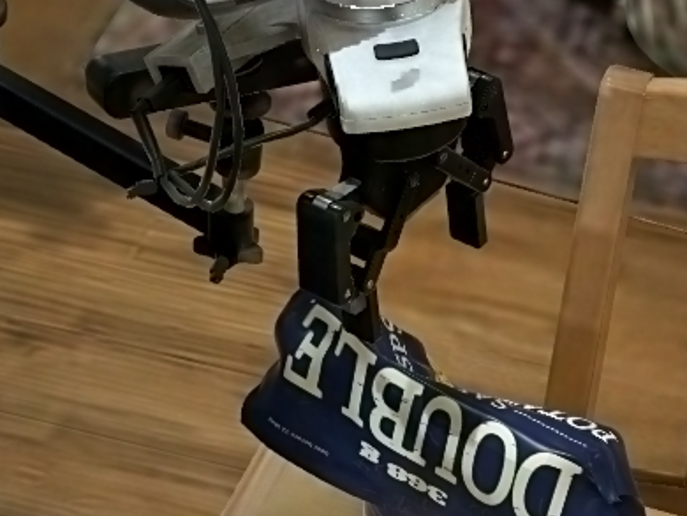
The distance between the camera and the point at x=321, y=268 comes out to 4.7 ft.
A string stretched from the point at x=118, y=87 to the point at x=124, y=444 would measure 4.7 ft.
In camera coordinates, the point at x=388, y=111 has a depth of 4.4 ft.
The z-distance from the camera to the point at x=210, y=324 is 10.3 ft.
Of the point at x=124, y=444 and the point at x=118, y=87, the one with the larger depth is the point at x=124, y=444.
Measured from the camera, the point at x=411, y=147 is 4.6 ft away.
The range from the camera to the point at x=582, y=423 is 5.1 ft.
